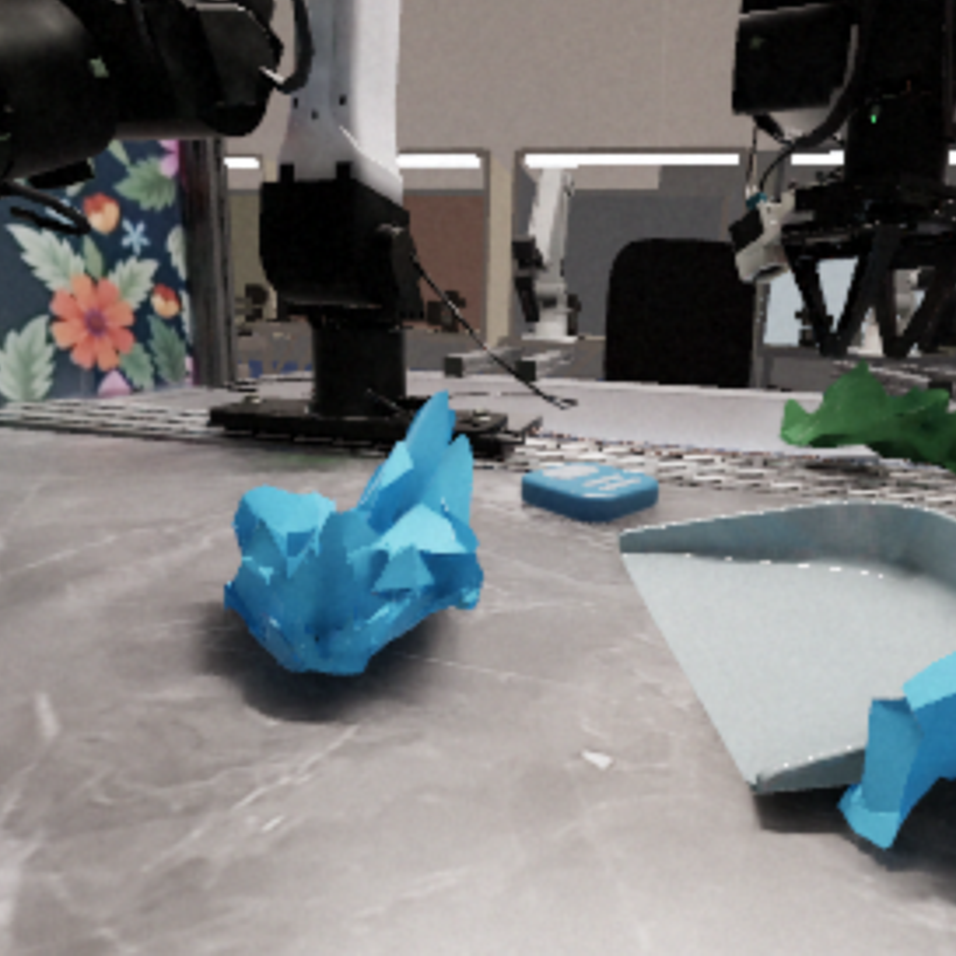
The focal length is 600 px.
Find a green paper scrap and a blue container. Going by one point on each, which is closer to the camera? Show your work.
Green paper scrap: pixel (898, 418), depth: about 37.0 cm
Blue container: pixel (614, 502), depth: about 27.7 cm
Comparison: 27.7 < 37.0
Closer to the camera: blue container
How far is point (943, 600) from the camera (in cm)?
20.6
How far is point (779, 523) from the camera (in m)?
0.23
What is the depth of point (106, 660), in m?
0.16
